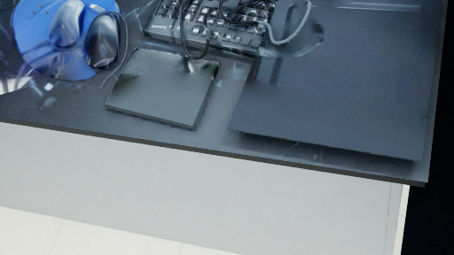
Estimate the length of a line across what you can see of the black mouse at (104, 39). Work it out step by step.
Actual size ≈ 6.9 cm
Opposite edges: (85, 38), (120, 41)
Size in pixels = √((120 − 85)² + (41 − 38)²) = 35 px
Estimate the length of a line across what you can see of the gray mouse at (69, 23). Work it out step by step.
Actual size ≈ 6.2 cm
Opposite edges: (52, 19), (81, 27)
Size in pixels = √((81 − 52)² + (27 − 19)²) = 30 px
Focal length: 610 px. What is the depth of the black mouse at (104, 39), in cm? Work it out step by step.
Distance = focal length × actual size ÷ size in pixels = 610 × 6.9 ÷ 35 = 120.3 cm
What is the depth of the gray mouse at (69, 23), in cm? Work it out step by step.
Distance = focal length × actual size ÷ size in pixels = 610 × 6.2 ÷ 30 = 126.1 cm
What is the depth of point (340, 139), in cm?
96.9
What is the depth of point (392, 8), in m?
1.078
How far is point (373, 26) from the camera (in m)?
1.067
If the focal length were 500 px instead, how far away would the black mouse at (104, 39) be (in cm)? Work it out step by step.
Distance = focal length × actual size ÷ size in pixels = 500 × 6.9 ÷ 35 = 98.6 cm
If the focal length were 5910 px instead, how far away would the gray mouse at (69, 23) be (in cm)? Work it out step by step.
Distance = focal length × actual size ÷ size in pixels = 5910 × 6.2 ÷ 30 = 1221.4 cm
